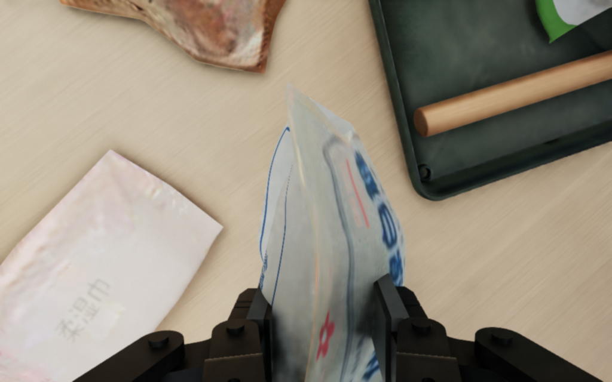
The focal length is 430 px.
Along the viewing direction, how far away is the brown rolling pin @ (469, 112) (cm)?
About 32.5 centimeters.
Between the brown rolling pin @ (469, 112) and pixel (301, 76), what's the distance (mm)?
~131 millimeters
